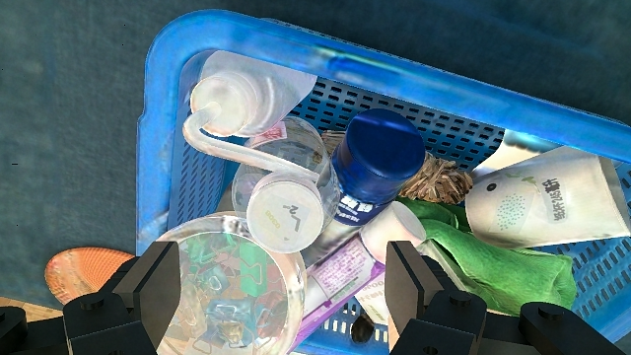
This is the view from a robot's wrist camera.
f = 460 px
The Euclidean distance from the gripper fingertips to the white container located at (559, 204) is 22 cm.
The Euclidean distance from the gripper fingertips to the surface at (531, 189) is 22 cm.
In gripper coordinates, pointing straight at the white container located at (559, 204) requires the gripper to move down.
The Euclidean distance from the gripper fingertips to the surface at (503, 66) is 24 cm.
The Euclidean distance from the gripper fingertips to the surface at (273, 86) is 12 cm.
